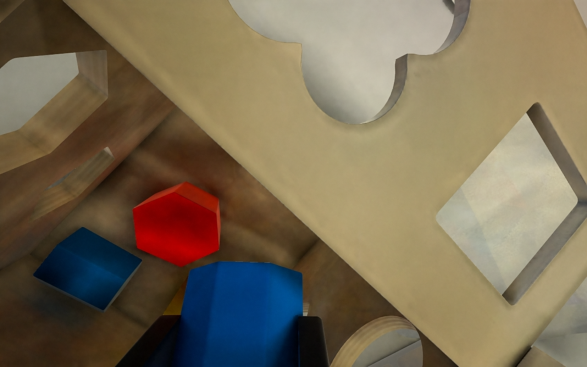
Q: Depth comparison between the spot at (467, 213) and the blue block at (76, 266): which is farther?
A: spot at (467, 213)
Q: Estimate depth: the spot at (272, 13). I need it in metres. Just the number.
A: 0.164
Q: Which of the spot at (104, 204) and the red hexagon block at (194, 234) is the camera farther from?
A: spot at (104, 204)
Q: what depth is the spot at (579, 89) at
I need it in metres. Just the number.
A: 0.061
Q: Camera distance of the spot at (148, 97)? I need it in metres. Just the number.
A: 0.107
